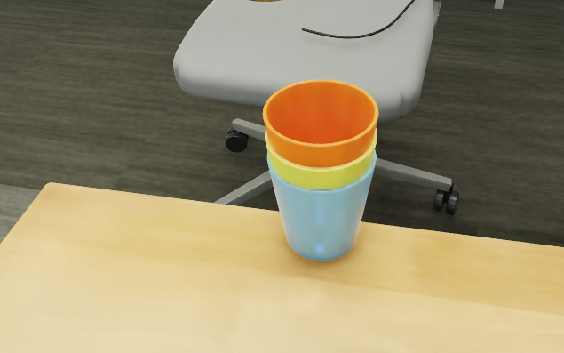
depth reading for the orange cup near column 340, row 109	44.4 cm.
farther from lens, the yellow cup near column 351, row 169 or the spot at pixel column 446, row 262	The spot at pixel column 446, row 262.
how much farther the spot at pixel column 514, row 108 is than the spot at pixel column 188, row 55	72.7 cm.
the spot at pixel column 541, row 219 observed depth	151.9 cm.
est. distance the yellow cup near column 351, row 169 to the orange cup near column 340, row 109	6.4 cm.
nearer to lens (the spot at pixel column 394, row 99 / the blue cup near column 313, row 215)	The blue cup near column 313, row 215.
